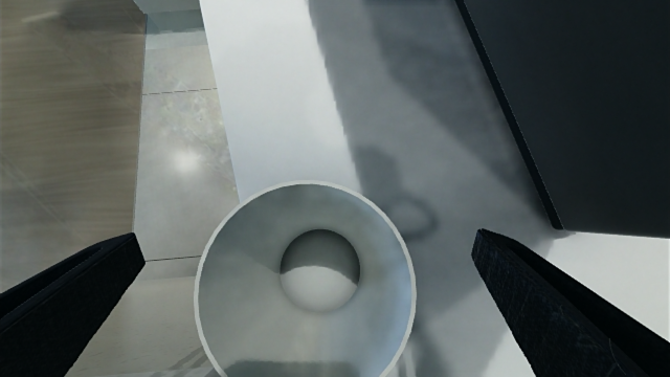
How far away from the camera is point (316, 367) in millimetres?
113

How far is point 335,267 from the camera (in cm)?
18.3

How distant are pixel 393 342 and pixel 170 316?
244 millimetres

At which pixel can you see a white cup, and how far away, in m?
(337, 284), 0.181 m

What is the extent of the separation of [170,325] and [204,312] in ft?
0.54

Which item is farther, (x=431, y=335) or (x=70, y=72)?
(x=70, y=72)

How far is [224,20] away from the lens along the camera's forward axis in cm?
22.8

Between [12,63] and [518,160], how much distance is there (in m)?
1.68

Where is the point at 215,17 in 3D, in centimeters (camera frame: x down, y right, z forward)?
(-13.9, -9.7, 22.9)

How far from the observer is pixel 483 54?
0.693 ft

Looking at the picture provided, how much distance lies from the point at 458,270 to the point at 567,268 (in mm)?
72

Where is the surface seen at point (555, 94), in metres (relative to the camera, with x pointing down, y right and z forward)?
(-0.044, 0.104, 0.133)

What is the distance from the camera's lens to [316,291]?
0.18 meters

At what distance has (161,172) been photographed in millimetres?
981

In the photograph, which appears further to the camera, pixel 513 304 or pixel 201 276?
pixel 201 276

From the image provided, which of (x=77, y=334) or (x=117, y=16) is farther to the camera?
(x=117, y=16)

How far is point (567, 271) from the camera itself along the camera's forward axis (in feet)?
0.61

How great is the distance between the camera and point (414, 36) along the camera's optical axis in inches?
8.81
